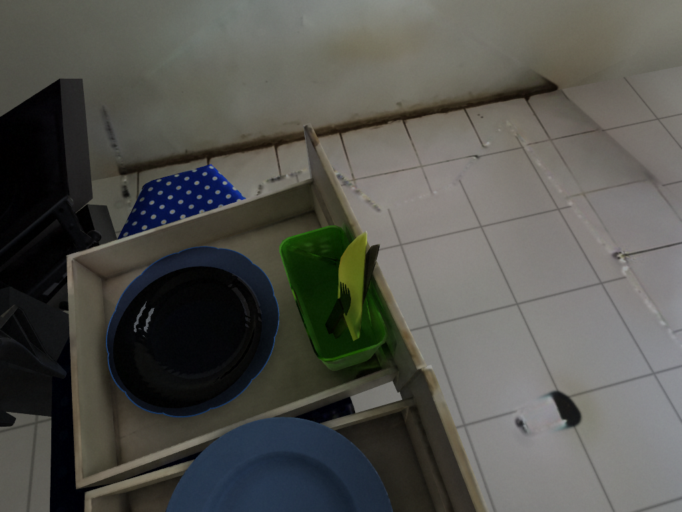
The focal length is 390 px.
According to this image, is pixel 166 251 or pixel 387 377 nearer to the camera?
pixel 387 377

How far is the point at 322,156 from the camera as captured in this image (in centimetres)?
53.0

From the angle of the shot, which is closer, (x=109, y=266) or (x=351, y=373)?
(x=351, y=373)

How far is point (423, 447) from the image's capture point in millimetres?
459

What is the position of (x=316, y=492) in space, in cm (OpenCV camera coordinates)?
(-2.9, 28.4, 47.2)

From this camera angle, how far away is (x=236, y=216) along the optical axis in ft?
2.072

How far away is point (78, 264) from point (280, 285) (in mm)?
300

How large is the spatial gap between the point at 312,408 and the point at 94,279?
0.401 m

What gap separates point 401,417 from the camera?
21.37 inches

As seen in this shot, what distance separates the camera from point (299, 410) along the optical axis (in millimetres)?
504

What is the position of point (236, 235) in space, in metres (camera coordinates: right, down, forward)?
(-0.179, -0.035, 0.674)

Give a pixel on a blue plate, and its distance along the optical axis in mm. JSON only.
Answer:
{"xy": [202, 360], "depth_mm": 551}

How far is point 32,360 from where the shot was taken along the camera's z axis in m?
0.336

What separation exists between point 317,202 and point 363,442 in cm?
35.6

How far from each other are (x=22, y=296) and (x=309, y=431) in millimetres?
570

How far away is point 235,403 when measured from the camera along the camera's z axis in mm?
554

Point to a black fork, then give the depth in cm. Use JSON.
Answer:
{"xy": [342, 306], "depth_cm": 49.7}

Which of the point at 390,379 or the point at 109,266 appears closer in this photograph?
the point at 390,379

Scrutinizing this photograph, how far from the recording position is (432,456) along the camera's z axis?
0.454 metres
